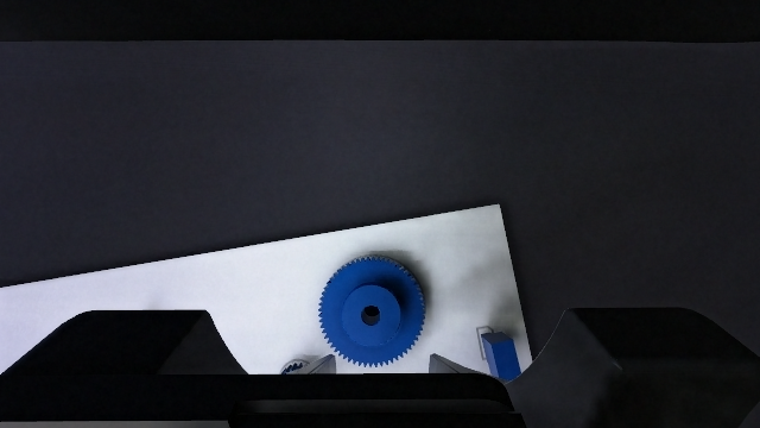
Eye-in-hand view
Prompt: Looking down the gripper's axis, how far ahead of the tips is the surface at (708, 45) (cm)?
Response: About 14 centimetres along the axis.

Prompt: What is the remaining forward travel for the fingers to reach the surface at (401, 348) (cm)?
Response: 3 centimetres more.

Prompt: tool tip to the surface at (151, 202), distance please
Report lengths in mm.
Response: That's about 180 millimetres.

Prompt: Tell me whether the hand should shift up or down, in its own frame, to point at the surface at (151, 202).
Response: In the tool frame, the vertical direction toward the surface at (151, 202) is up.

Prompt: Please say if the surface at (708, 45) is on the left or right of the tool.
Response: Right.

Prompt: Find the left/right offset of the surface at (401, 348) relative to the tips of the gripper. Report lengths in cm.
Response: About 1 centimetre to the right.

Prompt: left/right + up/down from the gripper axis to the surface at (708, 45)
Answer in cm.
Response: The gripper should go 22 centimetres right and 14 centimetres up.

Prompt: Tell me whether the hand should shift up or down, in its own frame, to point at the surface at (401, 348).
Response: Go down.

